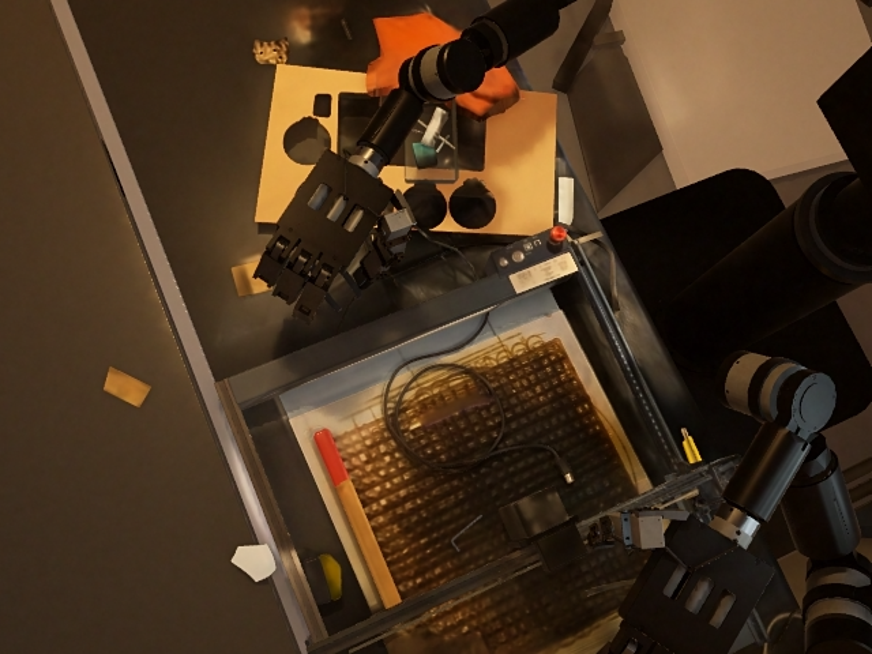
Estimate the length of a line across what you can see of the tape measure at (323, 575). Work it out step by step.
Actual size ~ 5.8 cm
Opposite edges: (318, 557), (331, 600)
Apparent size = sqrt((331 - 318)**2 + (600 - 557)**2) = 45 px
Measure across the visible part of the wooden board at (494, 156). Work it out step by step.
Actual size ~ 18.7 cm
Opposite edges: (491, 234), (497, 114)
Apparent size = sqrt((497 - 491)**2 + (234 - 114)**2) = 120 px
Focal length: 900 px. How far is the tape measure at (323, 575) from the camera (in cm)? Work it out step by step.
Depth = focal length * actual size / apparent size = 900 * 5.8 / 45 = 116.0 cm
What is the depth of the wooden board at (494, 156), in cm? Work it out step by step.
Depth = focal length * actual size / apparent size = 900 * 18.7 / 120 = 140.2 cm
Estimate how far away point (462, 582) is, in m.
1.132
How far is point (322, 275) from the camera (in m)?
1.083
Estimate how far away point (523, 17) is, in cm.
119.5
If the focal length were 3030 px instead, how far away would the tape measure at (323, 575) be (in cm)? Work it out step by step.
Depth = focal length * actual size / apparent size = 3030 * 5.8 / 45 = 390.5 cm
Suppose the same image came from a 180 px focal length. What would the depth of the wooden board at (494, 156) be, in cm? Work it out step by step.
Depth = focal length * actual size / apparent size = 180 * 18.7 / 120 = 28.1 cm
